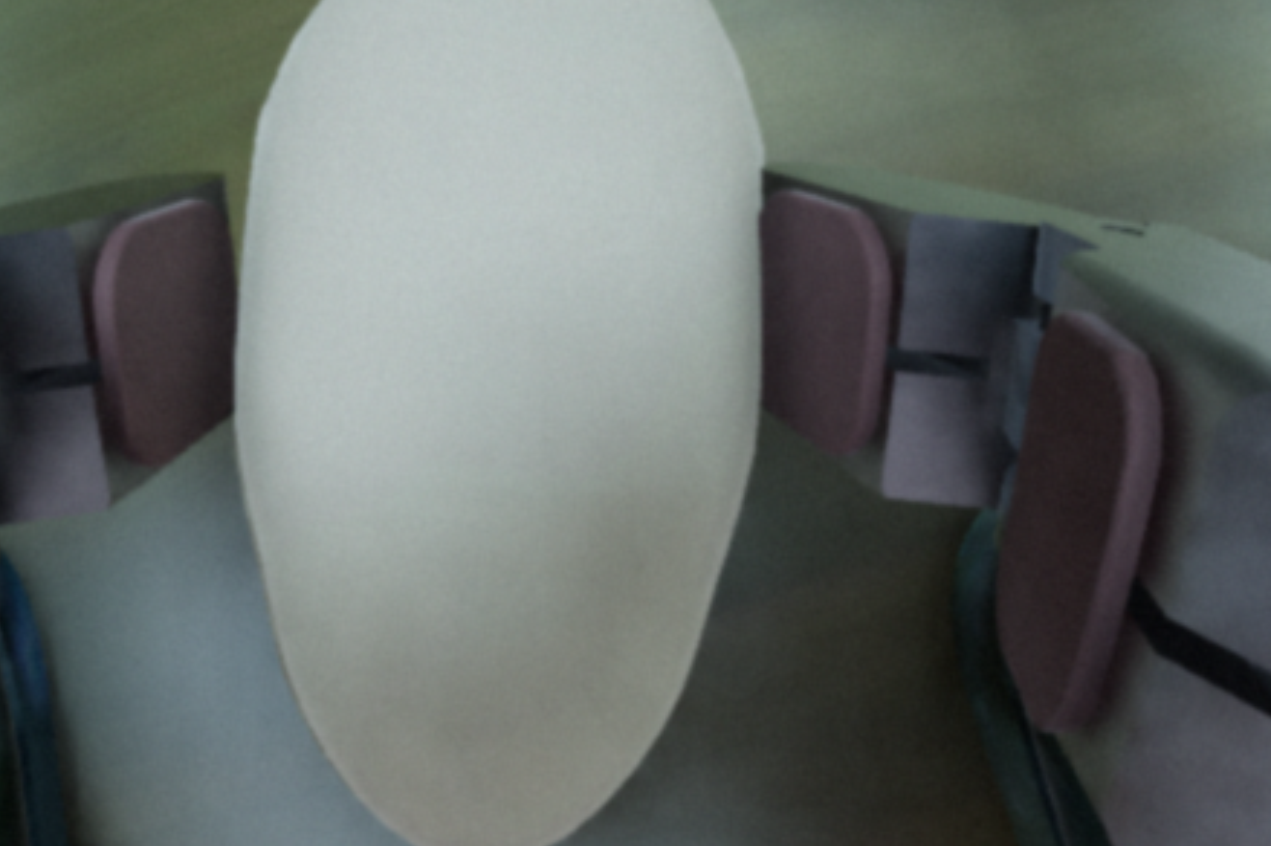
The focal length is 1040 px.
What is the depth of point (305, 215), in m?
0.120
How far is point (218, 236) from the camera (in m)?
0.128
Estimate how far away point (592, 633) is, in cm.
11.7
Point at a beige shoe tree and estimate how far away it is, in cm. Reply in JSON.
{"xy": [531, 389], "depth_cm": 11.5}
